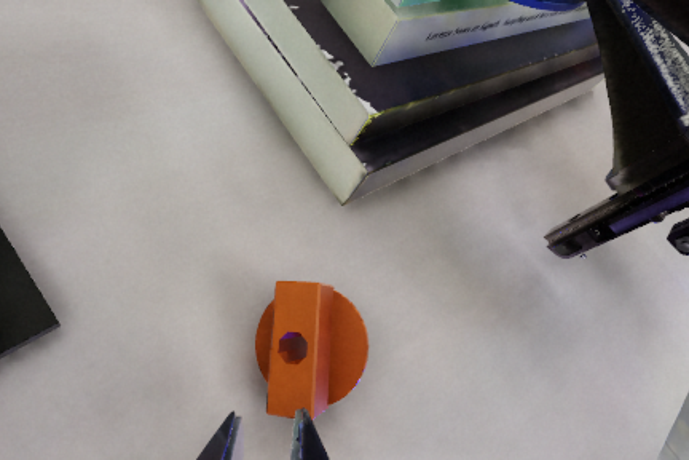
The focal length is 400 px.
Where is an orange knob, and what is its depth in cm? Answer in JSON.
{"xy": [310, 350], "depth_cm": 12.5}
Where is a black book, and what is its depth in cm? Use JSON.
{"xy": [335, 77], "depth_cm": 16.3}
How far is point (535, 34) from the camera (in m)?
0.242
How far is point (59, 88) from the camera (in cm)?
17.1
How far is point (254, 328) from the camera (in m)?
0.153
